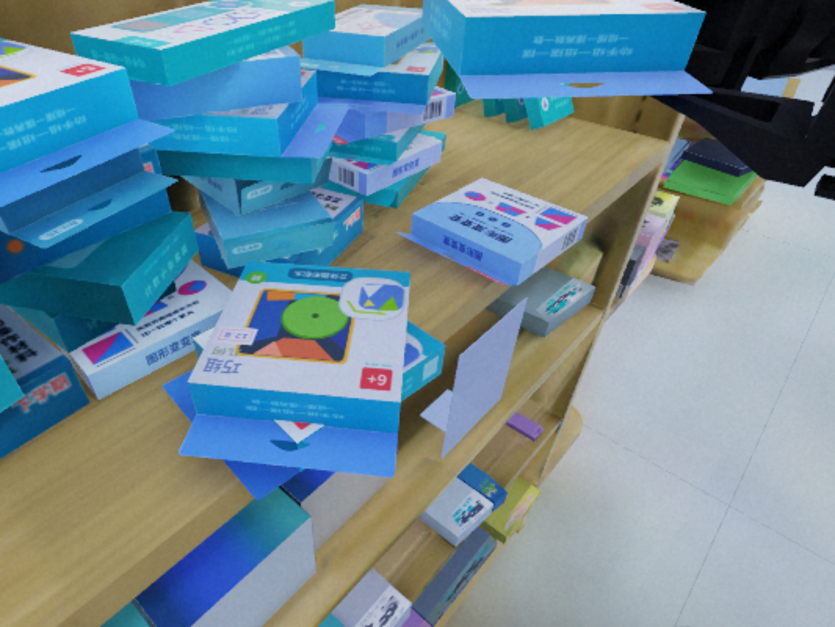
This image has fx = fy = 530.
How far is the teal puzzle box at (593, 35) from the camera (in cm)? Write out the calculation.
True size ≈ 13.2 cm
Edge pixels: (431, 38), (696, 34)
Size in pixels = √((696 - 431)² + (38 - 34)²) = 265 px
Depth = focal length · true size / size in pixels = 530 · 13.2 / 265 = 26.4 cm
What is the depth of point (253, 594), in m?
0.446
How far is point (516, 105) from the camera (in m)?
0.701
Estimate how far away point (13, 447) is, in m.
0.314
